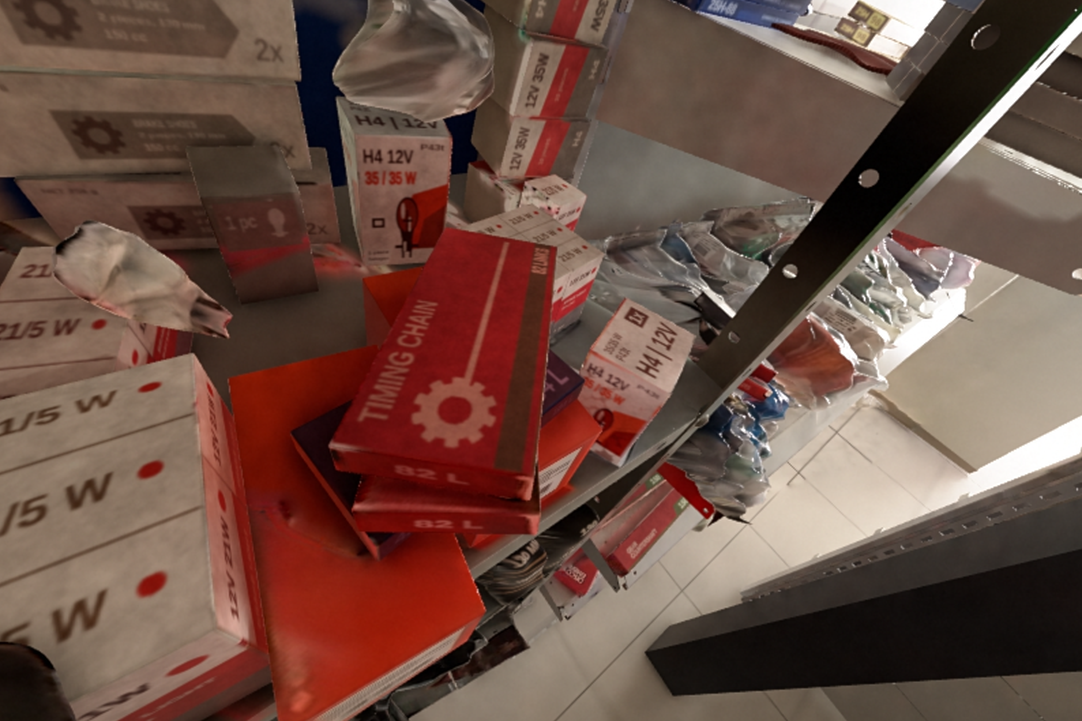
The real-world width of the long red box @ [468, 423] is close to 58 mm.
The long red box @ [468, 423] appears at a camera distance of 124 mm.
